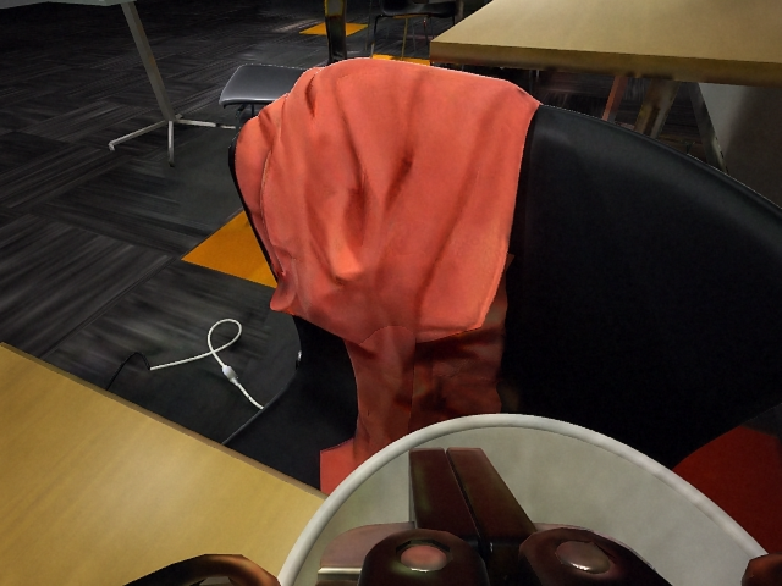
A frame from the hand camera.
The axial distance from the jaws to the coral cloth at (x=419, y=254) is 23.4 centimeters.
